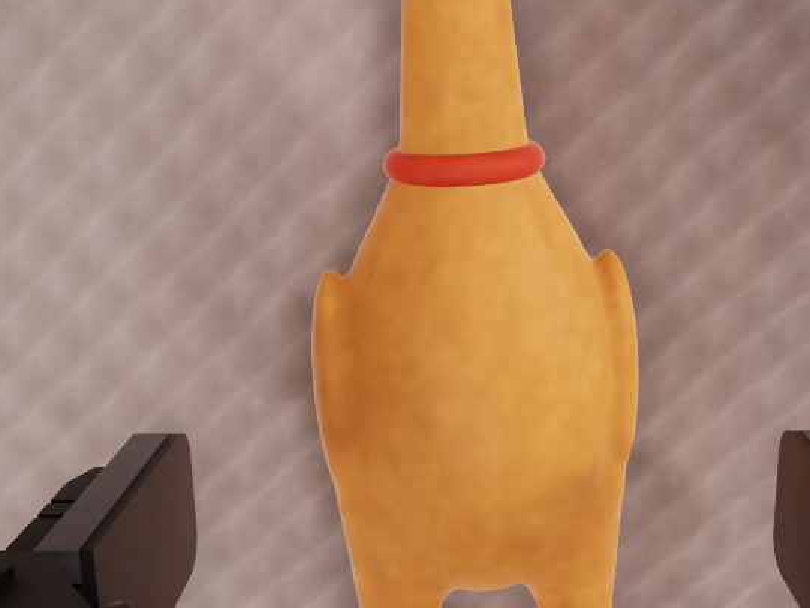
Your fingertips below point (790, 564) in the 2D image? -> No.
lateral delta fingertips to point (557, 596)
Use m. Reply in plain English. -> The side offset from the fingertips to point (557, 596) works out to 0.013 meters right.
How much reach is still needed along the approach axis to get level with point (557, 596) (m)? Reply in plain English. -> The approach depth from the fingertips to point (557, 596) is about 0.006 meters.
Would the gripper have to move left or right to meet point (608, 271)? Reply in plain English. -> From the hand's current position, point (608, 271) is to the right.
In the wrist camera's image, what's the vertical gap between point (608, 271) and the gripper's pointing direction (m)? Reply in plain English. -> In the end effector frame, the vertical misalignment between the approach axis and point (608, 271) is 0.030 meters up.
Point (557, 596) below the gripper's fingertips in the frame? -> Yes.
